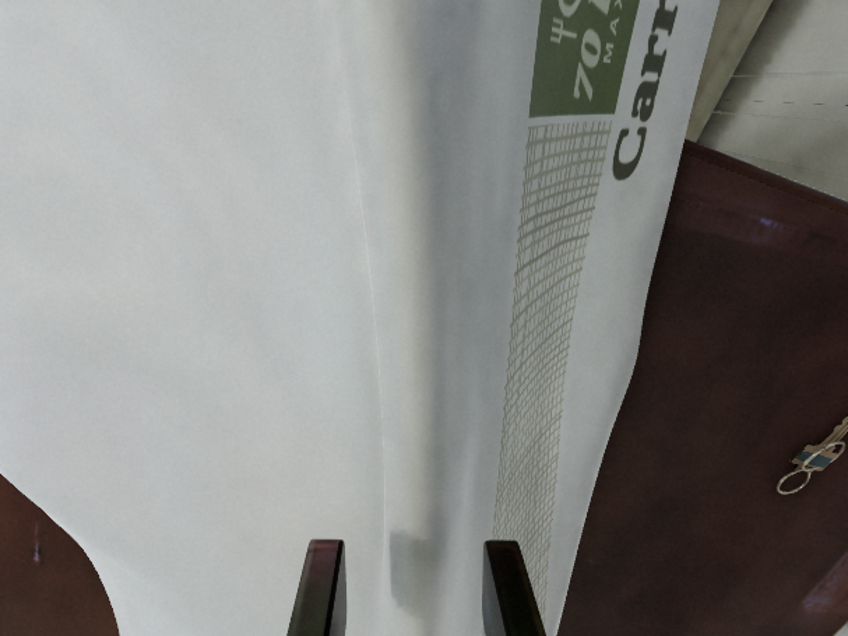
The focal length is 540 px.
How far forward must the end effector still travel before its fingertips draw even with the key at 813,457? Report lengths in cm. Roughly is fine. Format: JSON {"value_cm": 20}
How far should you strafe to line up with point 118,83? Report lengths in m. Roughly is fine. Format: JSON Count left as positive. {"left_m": 0.09}
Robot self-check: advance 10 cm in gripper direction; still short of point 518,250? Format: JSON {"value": false}
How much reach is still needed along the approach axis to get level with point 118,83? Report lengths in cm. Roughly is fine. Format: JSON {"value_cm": 9}
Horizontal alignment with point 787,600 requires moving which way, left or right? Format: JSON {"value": "right"}
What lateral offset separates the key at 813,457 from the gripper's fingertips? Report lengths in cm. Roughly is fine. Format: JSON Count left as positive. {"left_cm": -26}
